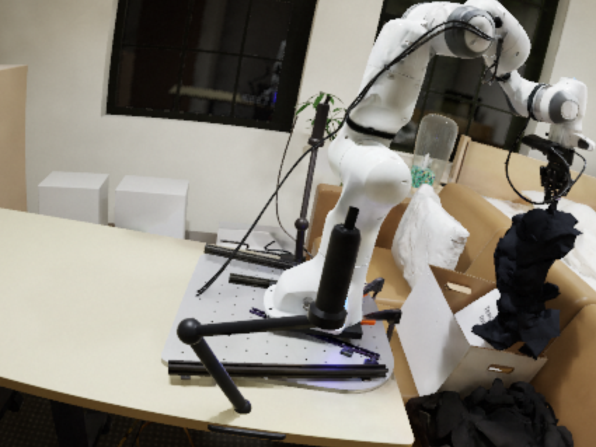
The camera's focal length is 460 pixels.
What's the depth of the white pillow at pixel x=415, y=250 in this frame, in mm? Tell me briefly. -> The white pillow at pixel x=415, y=250 sits about 1893mm away.
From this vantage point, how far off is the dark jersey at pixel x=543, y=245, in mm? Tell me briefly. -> 1122mm from the camera.
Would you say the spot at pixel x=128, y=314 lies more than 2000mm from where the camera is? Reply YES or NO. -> NO
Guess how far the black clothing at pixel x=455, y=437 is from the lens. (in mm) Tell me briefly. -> Around 1014mm.
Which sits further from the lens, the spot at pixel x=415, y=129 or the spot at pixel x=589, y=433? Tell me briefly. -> The more distant is the spot at pixel x=415, y=129.
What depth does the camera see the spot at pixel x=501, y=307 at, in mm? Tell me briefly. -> 1236mm or so.
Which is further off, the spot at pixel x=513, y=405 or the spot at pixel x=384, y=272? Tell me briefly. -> The spot at pixel x=384, y=272.
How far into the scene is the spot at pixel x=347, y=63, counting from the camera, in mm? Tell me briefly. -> 2668mm or so.
